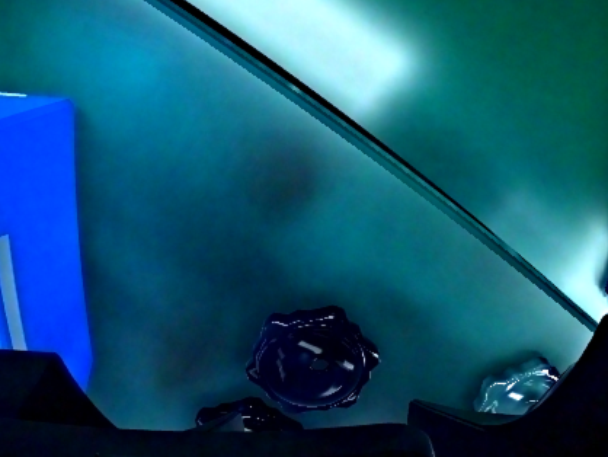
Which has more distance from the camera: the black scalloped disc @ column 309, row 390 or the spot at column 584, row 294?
The spot at column 584, row 294 is further.
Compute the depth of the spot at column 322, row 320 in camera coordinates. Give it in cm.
Around 16.3 cm.
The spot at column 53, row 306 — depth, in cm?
I'd estimate 13.9 cm.
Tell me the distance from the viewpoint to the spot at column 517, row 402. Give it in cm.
It's roughly 17.3 cm from the lens.
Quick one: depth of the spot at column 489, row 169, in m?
It's roughly 0.178 m from the lens.
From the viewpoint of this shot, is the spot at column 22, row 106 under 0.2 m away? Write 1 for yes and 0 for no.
1
